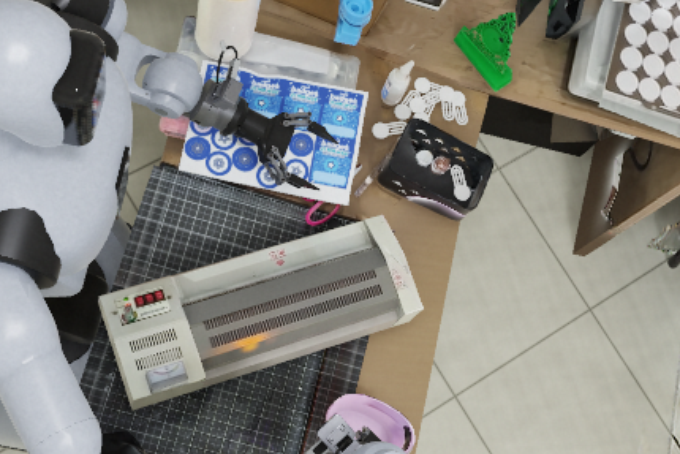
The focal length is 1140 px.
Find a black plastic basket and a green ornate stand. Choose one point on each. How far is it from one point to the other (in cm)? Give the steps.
Black plastic basket: pixel (416, 182), depth ≈ 209.9 cm
Green ornate stand: pixel (494, 56), depth ≈ 214.1 cm
Difference across the image ≈ 28.0 cm
Depth difference = 214.1 - 209.9 = 4.2 cm
Total distance = √(difference across the image² + depth difference²) = √(28.0² + 4.2²) = 28.3 cm
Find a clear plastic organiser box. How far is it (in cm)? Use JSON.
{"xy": [268, 56], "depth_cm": 204.8}
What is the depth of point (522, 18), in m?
2.128
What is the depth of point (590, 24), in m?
2.266
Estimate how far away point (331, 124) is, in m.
2.031
